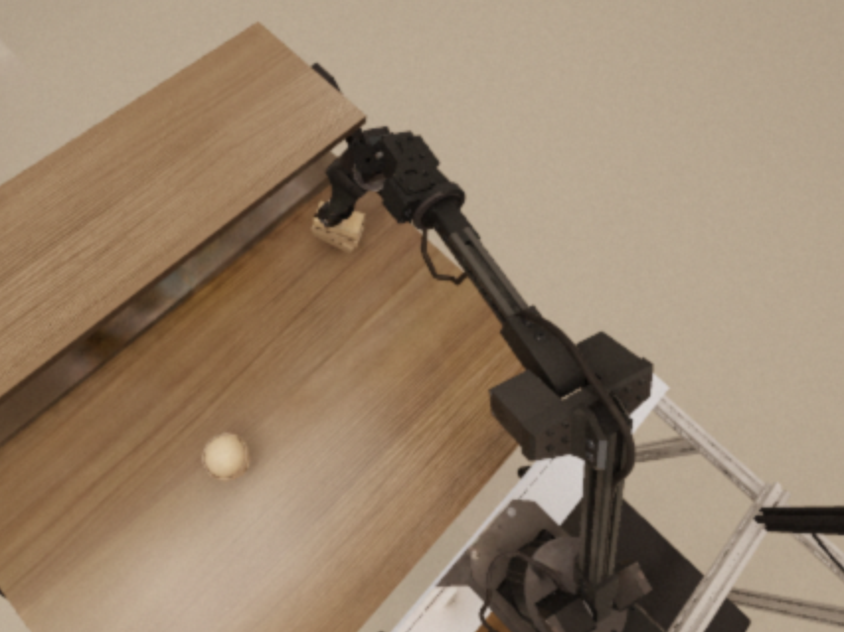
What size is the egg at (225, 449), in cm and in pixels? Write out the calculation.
Real size ~ 4.3 cm
Edge pixels: (225, 434), (225, 477)
Size in pixels = 477 - 434 = 43 px
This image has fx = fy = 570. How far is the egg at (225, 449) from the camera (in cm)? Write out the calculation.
Depth = focal length * real size / size in pixels = 570 * 4.3 / 43 = 57.0 cm
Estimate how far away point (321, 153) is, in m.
0.67
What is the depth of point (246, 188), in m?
0.64
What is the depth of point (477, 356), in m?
0.72
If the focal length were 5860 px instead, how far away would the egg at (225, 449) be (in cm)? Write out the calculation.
Depth = focal length * real size / size in pixels = 5860 * 4.3 / 43 = 586.0 cm
